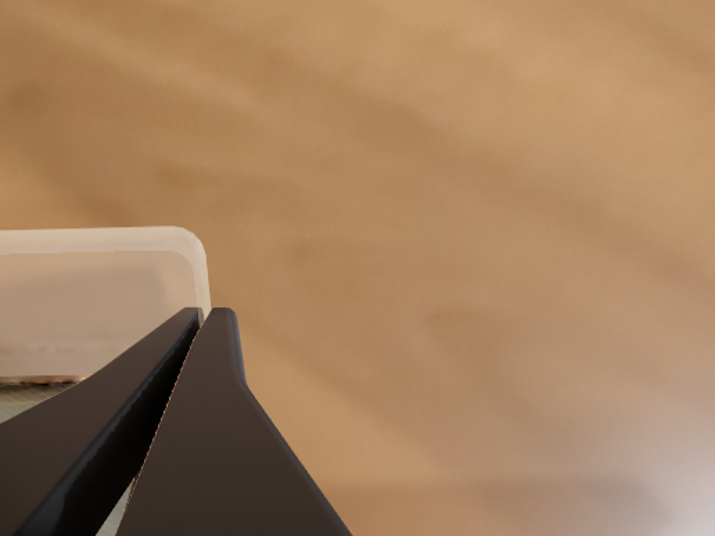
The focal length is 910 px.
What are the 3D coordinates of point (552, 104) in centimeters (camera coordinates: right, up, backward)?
(4.0, 3.4, -19.0)

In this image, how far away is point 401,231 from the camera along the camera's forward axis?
7.35 inches

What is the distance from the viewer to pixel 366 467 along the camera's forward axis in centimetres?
17.9

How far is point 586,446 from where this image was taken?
0.586ft

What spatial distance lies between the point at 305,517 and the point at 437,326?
0.113m

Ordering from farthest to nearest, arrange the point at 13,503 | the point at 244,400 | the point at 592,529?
the point at 592,529
the point at 244,400
the point at 13,503

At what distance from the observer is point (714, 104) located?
18.9 centimetres

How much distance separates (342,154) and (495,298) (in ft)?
0.142

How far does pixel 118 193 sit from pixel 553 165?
0.090 m

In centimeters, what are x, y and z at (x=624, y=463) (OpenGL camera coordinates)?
(5.2, -3.8, -17.8)

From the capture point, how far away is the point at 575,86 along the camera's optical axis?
0.190 meters

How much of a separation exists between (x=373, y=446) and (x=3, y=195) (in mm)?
93

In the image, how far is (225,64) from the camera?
0.635 feet

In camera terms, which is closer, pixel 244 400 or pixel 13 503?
pixel 13 503

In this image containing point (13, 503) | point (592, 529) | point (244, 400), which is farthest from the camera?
point (592, 529)

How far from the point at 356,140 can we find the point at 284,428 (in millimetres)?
61

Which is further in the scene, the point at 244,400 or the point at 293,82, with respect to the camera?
the point at 293,82

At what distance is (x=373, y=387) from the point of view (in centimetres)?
18.2

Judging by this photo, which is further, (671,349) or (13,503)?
(671,349)

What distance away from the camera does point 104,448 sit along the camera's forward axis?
0.090 metres

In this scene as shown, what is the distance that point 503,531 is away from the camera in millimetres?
177

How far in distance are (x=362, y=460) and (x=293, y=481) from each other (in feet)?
0.338

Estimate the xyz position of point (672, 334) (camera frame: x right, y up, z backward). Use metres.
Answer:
(0.063, -0.013, -0.182)
